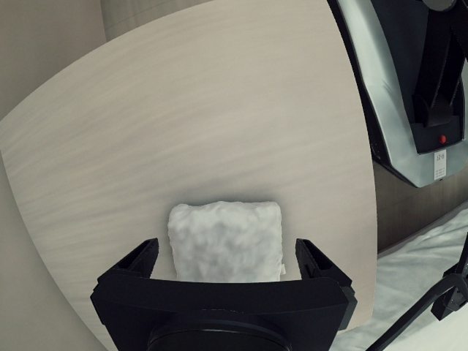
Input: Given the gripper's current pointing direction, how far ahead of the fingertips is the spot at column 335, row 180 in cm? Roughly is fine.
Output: 6 centimeters
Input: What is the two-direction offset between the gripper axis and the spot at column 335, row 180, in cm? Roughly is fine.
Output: 11 centimeters to the right / 4 centimeters up
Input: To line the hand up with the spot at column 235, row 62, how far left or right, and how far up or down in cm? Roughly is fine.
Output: 1 centimeter to the right, 15 centimeters up
